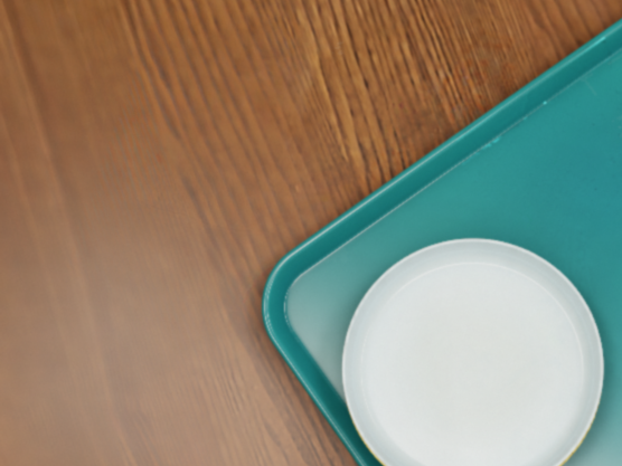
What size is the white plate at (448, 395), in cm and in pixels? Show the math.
Physical size ≈ 18.5 cm
Edge pixels: (380, 460), (564, 276)
Apparent size = sqrt((564 - 380)^2 + (460 - 276)^2) = 260 px
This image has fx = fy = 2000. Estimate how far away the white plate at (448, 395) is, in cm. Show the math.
Distance = focal length * physical size / apparent size = 2000 * 18.5 / 260 = 142.3 cm
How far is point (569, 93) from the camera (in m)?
1.464
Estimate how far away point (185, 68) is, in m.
1.478
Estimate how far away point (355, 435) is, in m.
1.433
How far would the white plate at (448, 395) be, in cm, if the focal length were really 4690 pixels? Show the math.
Distance = focal length * physical size / apparent size = 4690 * 18.5 / 260 = 333.7 cm
